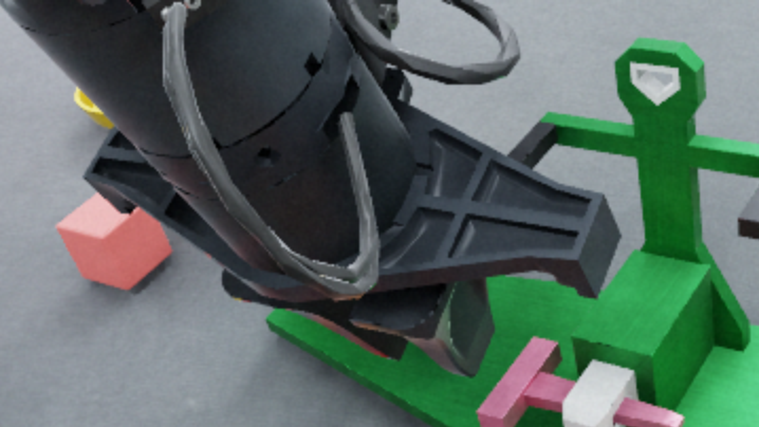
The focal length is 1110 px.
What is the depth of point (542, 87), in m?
0.685
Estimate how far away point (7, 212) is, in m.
0.669
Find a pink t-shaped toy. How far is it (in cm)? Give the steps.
Location: (504, 409)
Edges: (505, 374), (551, 410)
Size in pixels = sqrt((551 - 505)^2 + (410 - 374)^2) = 58 px
True size: about 2.4 cm
Distance = focal length * true size / size in pixels = 1110 * 2.4 / 58 = 45.9 cm
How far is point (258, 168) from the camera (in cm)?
25.2
